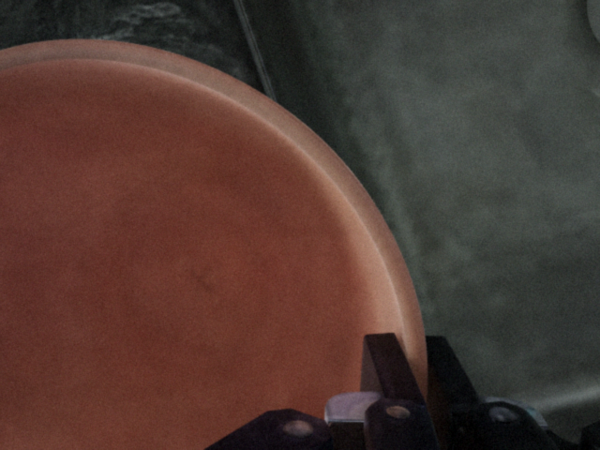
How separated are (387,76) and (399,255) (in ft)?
1.04

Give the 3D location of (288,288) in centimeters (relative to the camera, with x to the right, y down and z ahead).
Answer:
(-0.4, 2.0, 22.6)

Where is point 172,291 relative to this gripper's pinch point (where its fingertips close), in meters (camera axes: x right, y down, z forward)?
(-0.067, -0.014, 0.065)

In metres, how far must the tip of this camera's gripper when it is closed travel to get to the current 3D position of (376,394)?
0.03

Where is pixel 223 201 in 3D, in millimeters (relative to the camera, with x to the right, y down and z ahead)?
(-24, -8, 224)

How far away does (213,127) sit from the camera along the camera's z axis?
0.20 meters

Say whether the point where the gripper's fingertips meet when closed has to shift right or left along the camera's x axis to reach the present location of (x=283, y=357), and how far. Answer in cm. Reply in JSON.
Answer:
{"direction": "left", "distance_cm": 3.0}

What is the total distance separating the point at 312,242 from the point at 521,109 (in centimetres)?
27.3

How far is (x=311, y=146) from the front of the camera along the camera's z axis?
14.4 cm

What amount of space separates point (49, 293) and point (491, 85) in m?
0.31

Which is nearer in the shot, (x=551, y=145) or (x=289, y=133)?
(x=289, y=133)

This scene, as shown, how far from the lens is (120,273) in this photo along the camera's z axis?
237 mm

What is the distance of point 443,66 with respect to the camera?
1.448 ft

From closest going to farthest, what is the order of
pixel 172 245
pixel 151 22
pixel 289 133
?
1. pixel 289 133
2. pixel 172 245
3. pixel 151 22

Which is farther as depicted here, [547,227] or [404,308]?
[547,227]

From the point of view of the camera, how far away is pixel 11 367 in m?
0.22

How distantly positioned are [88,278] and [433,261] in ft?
0.92

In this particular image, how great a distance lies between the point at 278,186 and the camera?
209 mm

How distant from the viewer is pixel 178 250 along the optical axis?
232mm

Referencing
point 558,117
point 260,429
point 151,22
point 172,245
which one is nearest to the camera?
point 260,429

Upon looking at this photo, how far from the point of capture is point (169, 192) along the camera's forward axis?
0.23 metres

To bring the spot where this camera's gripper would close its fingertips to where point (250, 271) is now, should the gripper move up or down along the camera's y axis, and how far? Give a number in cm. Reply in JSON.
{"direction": "up", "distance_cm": 2.1}

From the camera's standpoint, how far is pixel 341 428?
0.13 m

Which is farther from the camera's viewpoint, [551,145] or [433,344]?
[551,145]

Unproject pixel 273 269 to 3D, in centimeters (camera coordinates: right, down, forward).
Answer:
(-0.9, 1.4, 22.7)

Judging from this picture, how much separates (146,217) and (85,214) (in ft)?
0.06

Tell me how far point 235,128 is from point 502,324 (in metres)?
0.33
